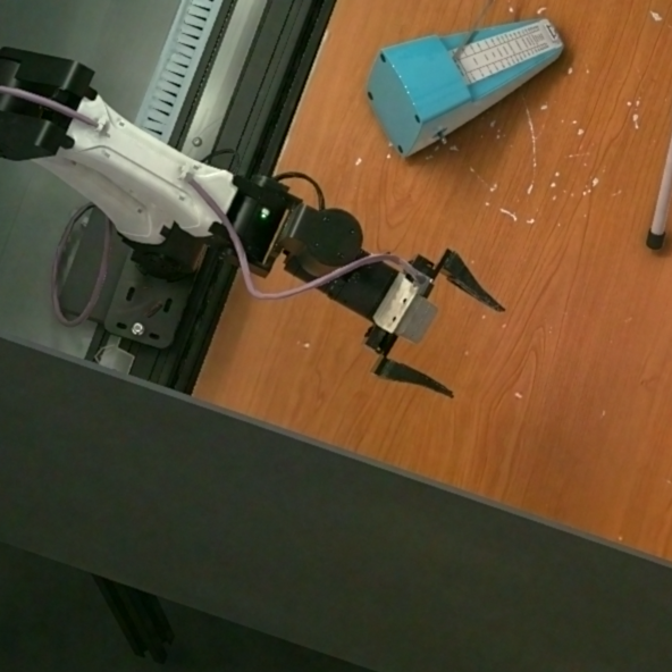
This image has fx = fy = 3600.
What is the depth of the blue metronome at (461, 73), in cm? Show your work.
Real span ~ 20.9 cm
Endpoints: (375, 113), (557, 30)
Span in the image = sqrt((557 - 375)**2 + (113 - 30)**2) = 200 px
Distance from the camera = focal length * real span / span in the image = 3600 * 20.9 / 200 = 376.2 cm
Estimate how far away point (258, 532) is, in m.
3.183
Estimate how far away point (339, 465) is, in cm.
277.6
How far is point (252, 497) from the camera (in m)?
3.029
